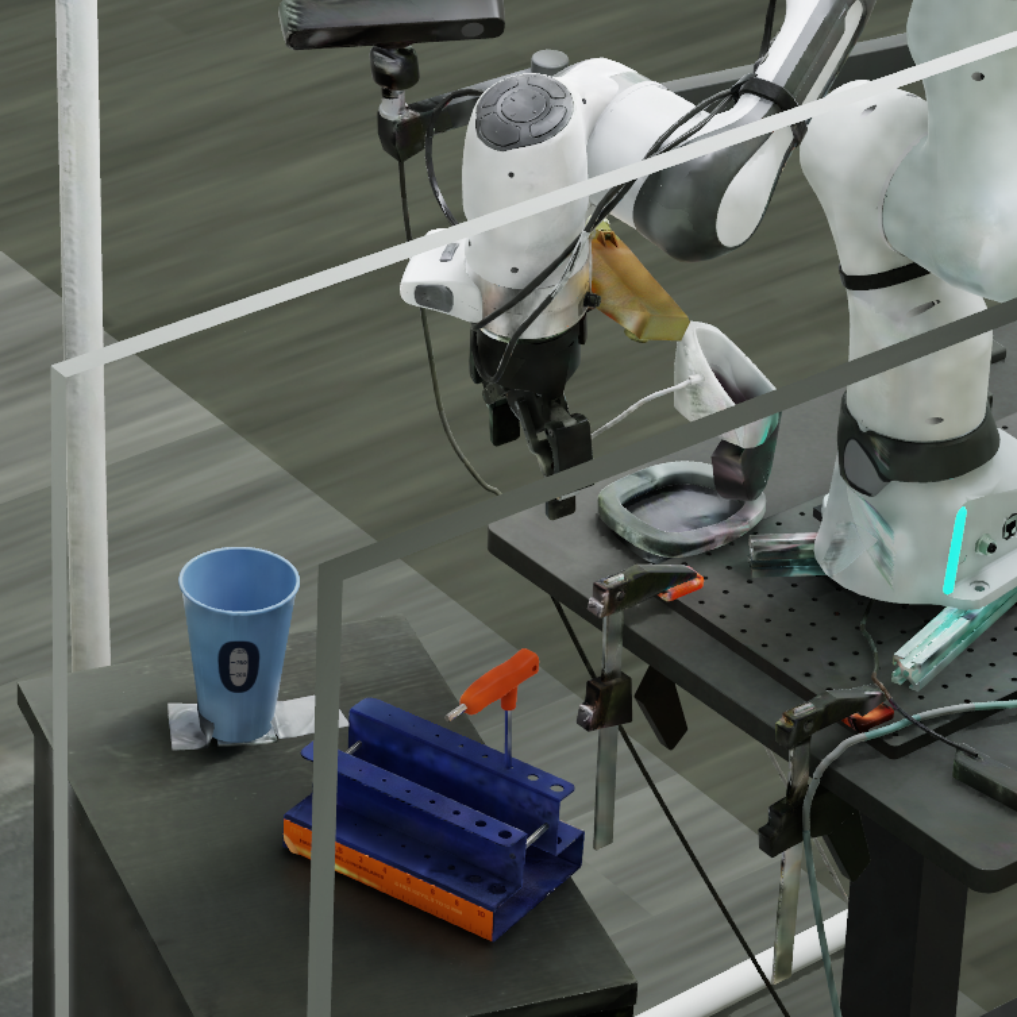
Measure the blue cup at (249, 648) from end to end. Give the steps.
Actual size ≈ 14.7 cm
Endpoints: (233, 547), (263, 735)
Apparent size = √((263 − 233)² + (735 − 547)²) = 190 px
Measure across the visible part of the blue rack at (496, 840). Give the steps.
Actual size ≈ 13.4 cm
Endpoints: (413, 906), (484, 744)
Apparent size = √((484 − 413)² + (906 − 744)²) = 177 px
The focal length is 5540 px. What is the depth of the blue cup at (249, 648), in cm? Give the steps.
Depth = focal length × actual size / apparent size = 5540 × 14.7 / 190 = 428.6 cm
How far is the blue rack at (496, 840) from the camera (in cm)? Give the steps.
Depth = focal length × actual size / apparent size = 5540 × 13.4 / 177 = 419.4 cm
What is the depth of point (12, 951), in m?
5.58
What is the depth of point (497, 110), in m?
3.81
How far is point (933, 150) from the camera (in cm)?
417.0
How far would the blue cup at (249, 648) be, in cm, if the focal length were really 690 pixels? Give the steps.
Depth = focal length × actual size / apparent size = 690 × 14.7 / 190 = 53.4 cm
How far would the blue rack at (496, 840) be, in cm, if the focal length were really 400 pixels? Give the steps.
Depth = focal length × actual size / apparent size = 400 × 13.4 / 177 = 30.3 cm
